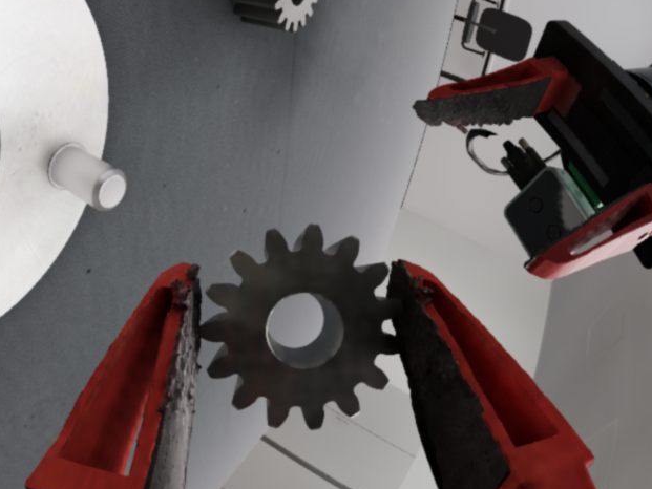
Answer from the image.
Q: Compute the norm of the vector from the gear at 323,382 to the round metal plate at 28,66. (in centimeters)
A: About 11.6 cm
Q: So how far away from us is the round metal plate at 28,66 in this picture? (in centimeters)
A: About 9.4 cm
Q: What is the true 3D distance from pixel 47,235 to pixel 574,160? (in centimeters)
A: About 22.7 cm
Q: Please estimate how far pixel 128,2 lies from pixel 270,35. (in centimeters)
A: About 10.3 cm
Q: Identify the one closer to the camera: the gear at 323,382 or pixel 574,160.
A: The gear at 323,382
